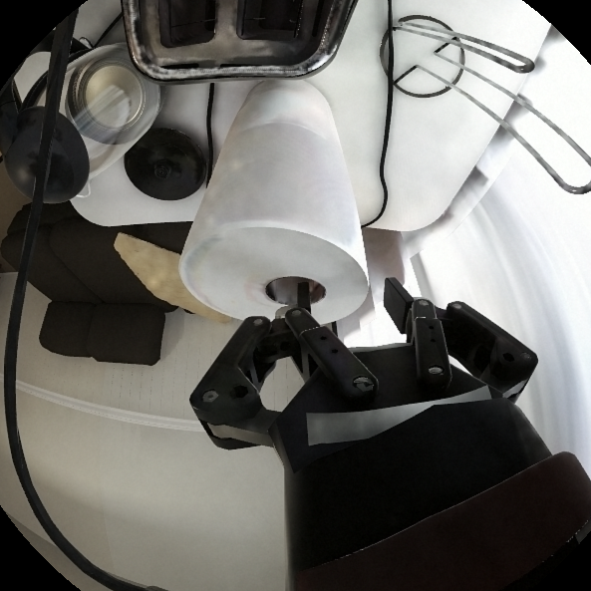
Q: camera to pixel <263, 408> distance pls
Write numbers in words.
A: eighty-one millimetres
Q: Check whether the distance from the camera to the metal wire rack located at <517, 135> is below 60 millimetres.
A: no
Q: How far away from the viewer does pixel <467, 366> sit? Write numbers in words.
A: one hundred four millimetres
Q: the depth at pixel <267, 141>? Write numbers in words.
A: one hundred fifty-one millimetres
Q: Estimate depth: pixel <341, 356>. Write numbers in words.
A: eighty-four millimetres
